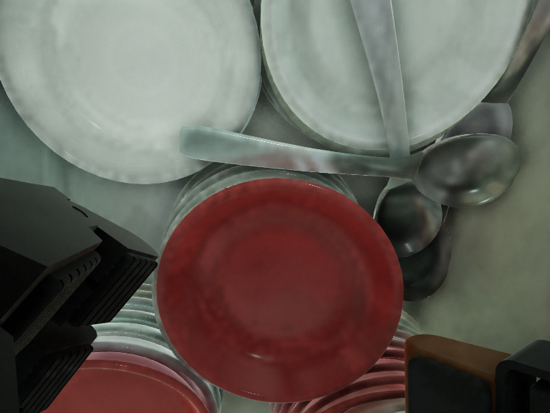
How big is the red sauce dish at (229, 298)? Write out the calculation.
Real span: about 9.4 cm
Edge pixels: (156, 290), (403, 290)
Span in pixels = 403 - 156 = 247 px
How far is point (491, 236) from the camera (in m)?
0.169
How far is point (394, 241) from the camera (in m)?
0.188
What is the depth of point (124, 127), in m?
0.153
